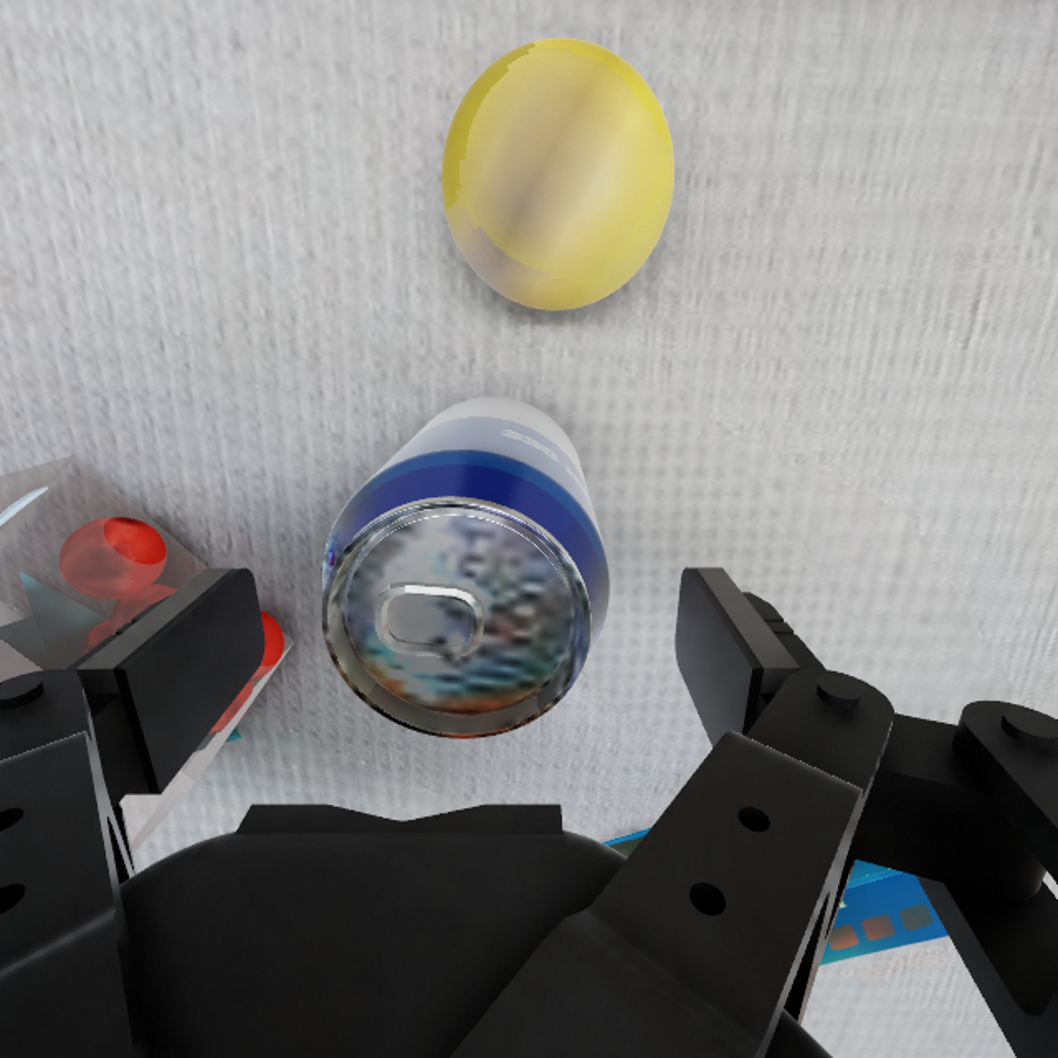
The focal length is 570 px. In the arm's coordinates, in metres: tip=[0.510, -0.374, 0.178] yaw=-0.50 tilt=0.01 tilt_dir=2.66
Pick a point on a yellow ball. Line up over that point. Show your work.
Yellow ball: pixel (586, 144)
Where the gripper would land: (499, 478)
Gap right in the picture ≈ 0.025 m
Gap up in the picture ≈ 0.092 m
Picture right, in the arm's axes = (cos(yaw), sin(yaw)) = (cos(-0.50), sin(-0.50)) = (0.878, -0.479)
Picture up, in the arm's axes = (-sin(yaw), cos(yaw)) = (0.479, 0.878)
Move = gap right × picture right + gap up × picture up = 0.025 × (0.878, -0.479) + 0.092 × (0.479, 0.878) = (0.066, 0.069) m
Goal = tip + move = (0.510, -0.374) + (0.066, 0.069) = (0.576, -0.305) m
Length of the move = √(0.066² + 0.069²) = 0.095 m
Lined up to begin with (within 0.02 m)? 0.095 ≥ 0.02, so no
